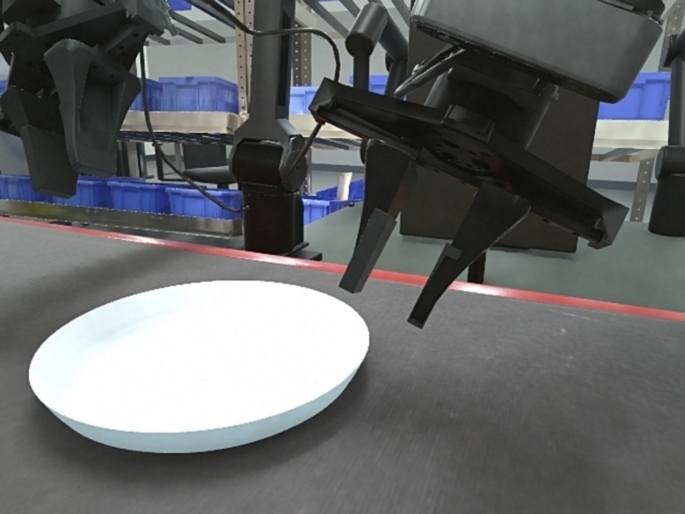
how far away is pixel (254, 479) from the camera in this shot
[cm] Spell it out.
twenty-one centimetres
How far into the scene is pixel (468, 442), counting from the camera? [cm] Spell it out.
twenty-four centimetres
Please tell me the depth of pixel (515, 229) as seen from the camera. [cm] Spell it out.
seventy-eight centimetres
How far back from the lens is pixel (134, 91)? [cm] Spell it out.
thirty-two centimetres
